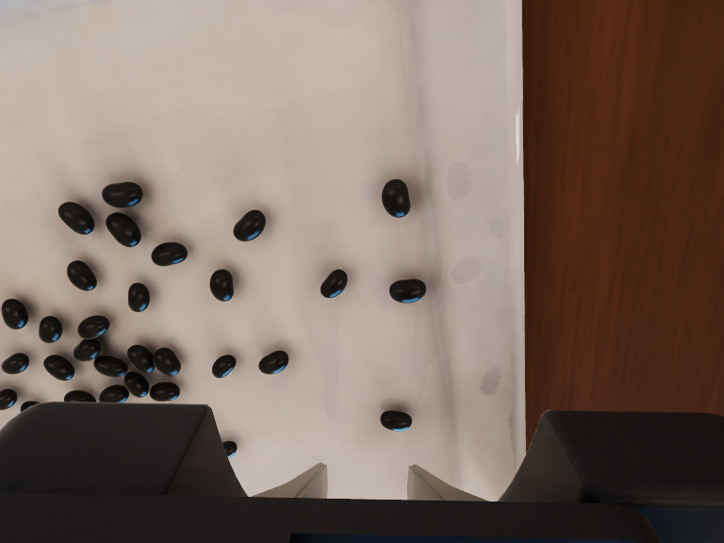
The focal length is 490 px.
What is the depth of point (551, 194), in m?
0.127
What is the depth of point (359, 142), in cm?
11.9
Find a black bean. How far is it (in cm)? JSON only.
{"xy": [393, 422], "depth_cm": 15.6}
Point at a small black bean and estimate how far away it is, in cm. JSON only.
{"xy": [336, 279], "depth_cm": 13.2}
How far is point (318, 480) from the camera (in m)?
0.126
